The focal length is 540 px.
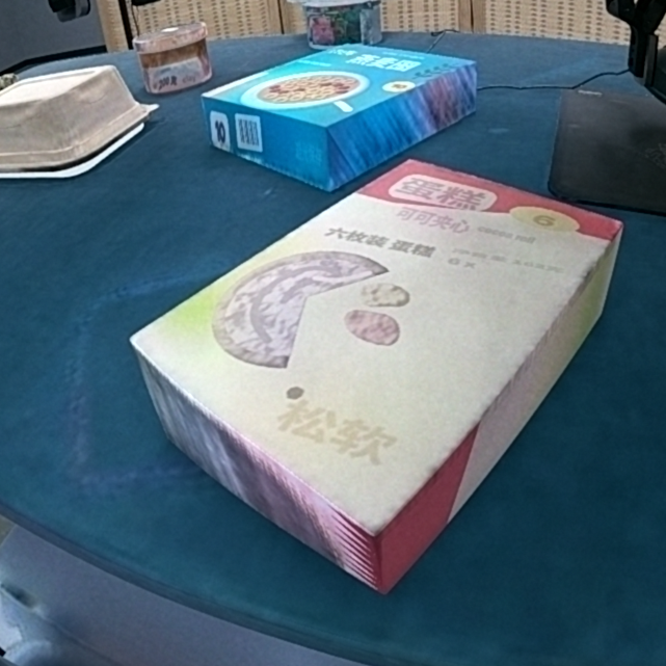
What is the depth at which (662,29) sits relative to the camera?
2.306 feet

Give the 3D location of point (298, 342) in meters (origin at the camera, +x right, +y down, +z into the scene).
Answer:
(-0.010, 0.003, 0.156)

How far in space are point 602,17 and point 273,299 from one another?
3.144ft

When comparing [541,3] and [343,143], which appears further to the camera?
[541,3]

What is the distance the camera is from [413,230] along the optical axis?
19.2 cm

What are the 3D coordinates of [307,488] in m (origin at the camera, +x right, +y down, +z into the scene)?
(-0.006, 0.036, 0.122)

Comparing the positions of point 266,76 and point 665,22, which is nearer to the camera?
point 266,76

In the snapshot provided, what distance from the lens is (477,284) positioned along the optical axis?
166 mm

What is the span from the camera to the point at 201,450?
16.8 centimetres

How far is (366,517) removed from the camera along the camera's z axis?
0.369ft

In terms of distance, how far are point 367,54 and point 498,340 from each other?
0.347m

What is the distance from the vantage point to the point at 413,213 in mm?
201

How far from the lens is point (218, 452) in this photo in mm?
155

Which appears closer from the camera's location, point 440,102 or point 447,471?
point 447,471

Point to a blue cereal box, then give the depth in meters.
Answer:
[305, 124], 0.297 meters

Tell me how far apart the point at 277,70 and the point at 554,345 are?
0.335 metres

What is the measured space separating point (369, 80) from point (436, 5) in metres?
0.858

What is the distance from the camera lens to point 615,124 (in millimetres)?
352

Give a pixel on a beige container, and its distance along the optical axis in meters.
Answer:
(77, 109), 0.375 meters
